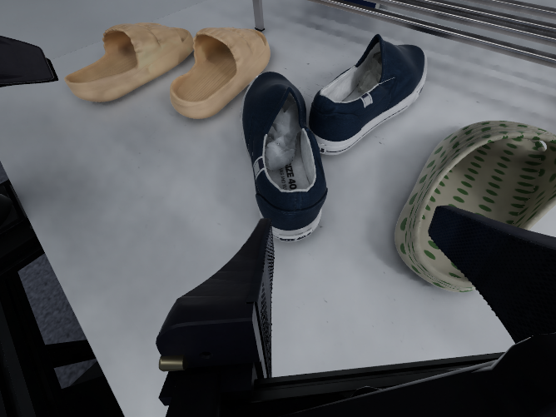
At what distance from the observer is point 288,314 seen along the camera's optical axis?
189 millimetres

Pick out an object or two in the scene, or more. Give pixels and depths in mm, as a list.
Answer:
- dark blue shoe (297,208): 163 mm
- yellow slipper (134,59): 385 mm

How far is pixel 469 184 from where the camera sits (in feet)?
0.707

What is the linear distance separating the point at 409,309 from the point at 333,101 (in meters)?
0.218

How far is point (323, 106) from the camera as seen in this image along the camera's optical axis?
21.4cm

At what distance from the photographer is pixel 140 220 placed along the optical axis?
0.246 metres

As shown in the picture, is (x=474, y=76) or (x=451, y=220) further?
(x=474, y=76)

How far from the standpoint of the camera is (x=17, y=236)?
0.831ft

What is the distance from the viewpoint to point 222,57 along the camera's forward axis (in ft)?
1.226

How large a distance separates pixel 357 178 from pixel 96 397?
661 mm

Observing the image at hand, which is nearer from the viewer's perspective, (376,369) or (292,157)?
(376,369)

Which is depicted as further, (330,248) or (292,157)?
(292,157)

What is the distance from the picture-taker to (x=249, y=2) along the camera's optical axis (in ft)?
1.768

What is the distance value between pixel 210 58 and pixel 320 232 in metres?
0.378

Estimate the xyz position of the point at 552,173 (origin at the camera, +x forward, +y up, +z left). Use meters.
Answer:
(0.197, 0.037, -0.289)

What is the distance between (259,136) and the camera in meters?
0.220

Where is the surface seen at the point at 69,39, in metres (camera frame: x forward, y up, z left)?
(0.485, 0.403, 0.492)

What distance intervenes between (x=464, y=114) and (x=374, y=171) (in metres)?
0.192
